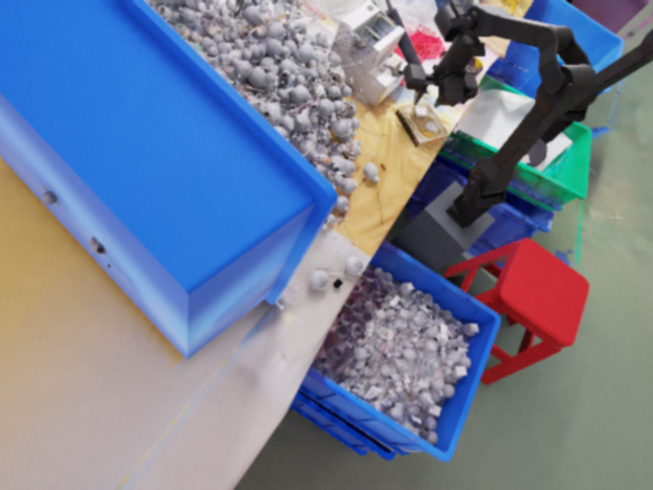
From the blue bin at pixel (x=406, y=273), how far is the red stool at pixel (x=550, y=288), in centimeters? The real-world distance between the blue bin at pixel (x=406, y=273) and the red stool at pixel (x=550, y=288) is approximately 54.2 cm.
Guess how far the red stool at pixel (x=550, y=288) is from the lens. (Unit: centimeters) From the viewpoint of this photo, the red stool at pixel (x=550, y=288) is 140.8 cm away.
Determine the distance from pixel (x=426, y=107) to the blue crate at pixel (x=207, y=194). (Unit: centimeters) The actual distance between pixel (x=426, y=107) and the blue crate at pixel (x=207, y=194) is close to 86.0 cm.
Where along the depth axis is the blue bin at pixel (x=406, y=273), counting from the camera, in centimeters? The range from the camera to the blue bin at pixel (x=406, y=273) is 120.4 cm.
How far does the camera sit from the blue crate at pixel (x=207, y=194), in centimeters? The blue crate at pixel (x=207, y=194) is at a depth of 46.9 cm.
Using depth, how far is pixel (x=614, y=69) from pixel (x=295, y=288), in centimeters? From pixel (x=614, y=69) to pixel (x=295, y=288) it is 94.3 cm.
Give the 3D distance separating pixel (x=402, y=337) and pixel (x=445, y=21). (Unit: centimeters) The 3D distance between pixel (x=402, y=337) and pixel (x=445, y=21) comes to 75.5 cm.
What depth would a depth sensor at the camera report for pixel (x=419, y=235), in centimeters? Pixel (x=419, y=235) has a depth from the camera of 112.5 cm.
